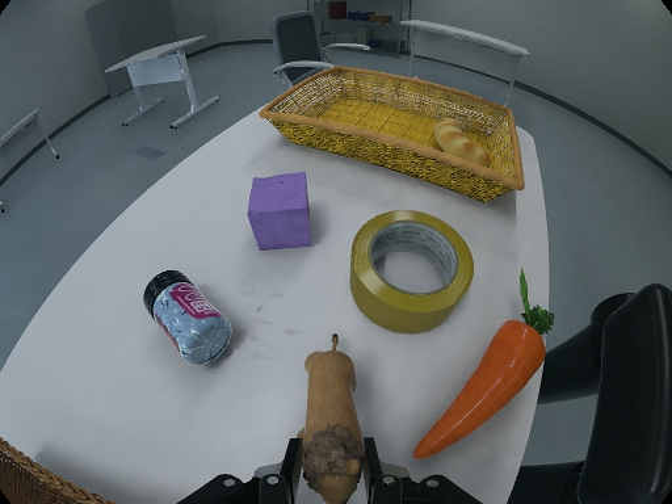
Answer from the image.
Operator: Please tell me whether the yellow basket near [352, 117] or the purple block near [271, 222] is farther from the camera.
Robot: Farther: the yellow basket
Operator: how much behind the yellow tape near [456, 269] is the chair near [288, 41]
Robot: The chair near [288, 41] is 91.4 cm farther back.
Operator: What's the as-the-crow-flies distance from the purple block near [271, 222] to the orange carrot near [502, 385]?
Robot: Straight line: 24.9 cm.
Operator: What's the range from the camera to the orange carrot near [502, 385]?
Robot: Its depth is about 16.9 cm.
